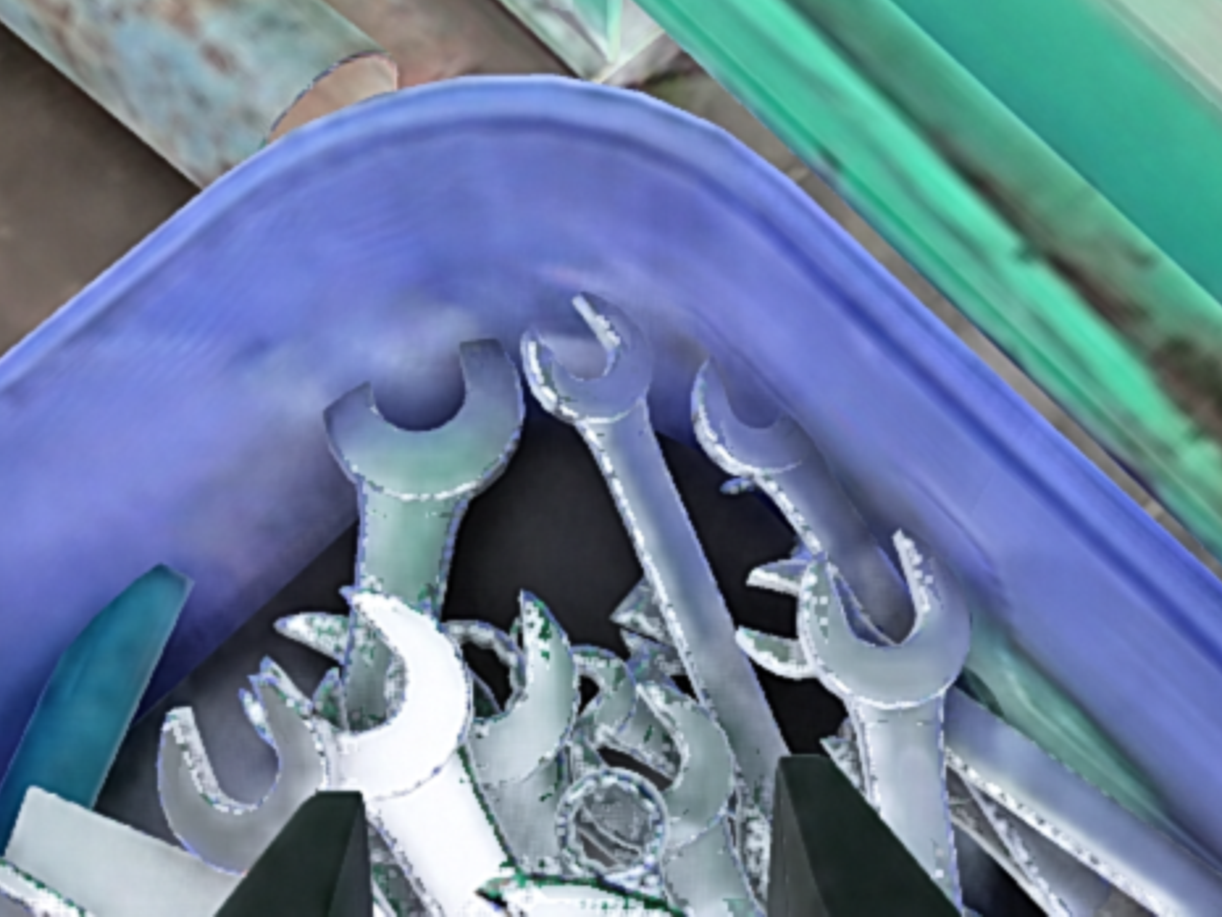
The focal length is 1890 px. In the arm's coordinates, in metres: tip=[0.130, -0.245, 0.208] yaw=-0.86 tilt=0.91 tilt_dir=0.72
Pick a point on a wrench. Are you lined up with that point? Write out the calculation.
Wrench: at (907, 802)
Spot straight below the gripper: below the picture
Error right in the picture ≈ 0.054 m
Error up in the picture ≈ 0.032 m
Picture right, in the arm's axes = (cos(yaw), sin(yaw)) = (cos(-0.86), sin(-0.86)) = (0.652, -0.758)
Picture up, in the arm's axes = (-sin(yaw), cos(yaw)) = (0.758, 0.652)
Move = error right * picture right + error up * picture up = 0.054 * (0.652, -0.758) + 0.032 * (0.758, 0.652) = (0.059, -0.020) m
Goal = tip + move = (0.130, -0.245) + (0.059, -0.020) = (0.189, -0.265) m
Length of the move = sqrt(0.059^2 + (-0.020)^2) = 0.062 m
Lined up (within 0.02 m)? 0.062 >= 0.02, so no
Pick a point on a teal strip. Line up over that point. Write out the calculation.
Teal strip: at (101, 713)
Spot straight below the gripper: below the picture
Error right in the picture ≈ -0.089 m
Error up in the picture ≈ 0.056 m
Picture right, in the arm's axes = (cos(yaw), sin(yaw)) = (cos(-0.86), sin(-0.86)) = (0.652, -0.758)
Picture up, in the arm's axes = (-sin(yaw), cos(yaw)) = (0.758, 0.652)
Move = error right * picture right + error up * picture up = -0.089 * (0.652, -0.758) + 0.056 * (0.758, 0.652) = (-0.016, 0.104) m
Goal = tip + move = (0.130, -0.245) + (-0.016, 0.104) = (0.114, -0.141) m
Length of the move = sqrt((-0.016)^2 + 0.104^2) = 0.105 m
Lined up already (within 0.02 m)? 0.105 >= 0.02, so no
